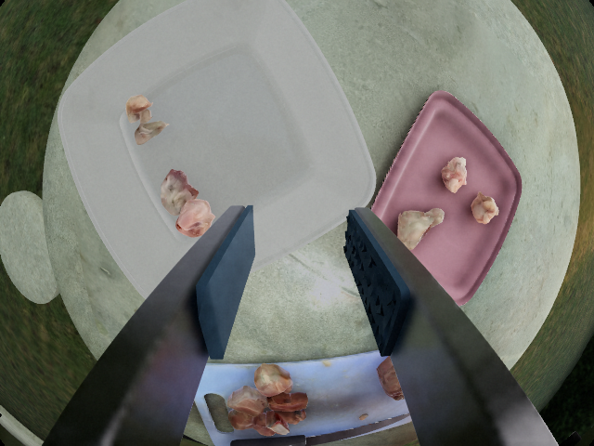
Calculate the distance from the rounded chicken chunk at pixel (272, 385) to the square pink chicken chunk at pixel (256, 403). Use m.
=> 0.046
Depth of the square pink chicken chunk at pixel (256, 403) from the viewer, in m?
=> 0.217
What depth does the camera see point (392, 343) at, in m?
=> 0.046
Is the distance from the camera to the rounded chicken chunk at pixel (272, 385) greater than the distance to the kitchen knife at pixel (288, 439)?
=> No
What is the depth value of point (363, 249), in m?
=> 0.066
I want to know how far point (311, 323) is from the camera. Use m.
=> 0.223
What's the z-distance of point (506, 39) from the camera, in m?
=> 0.185
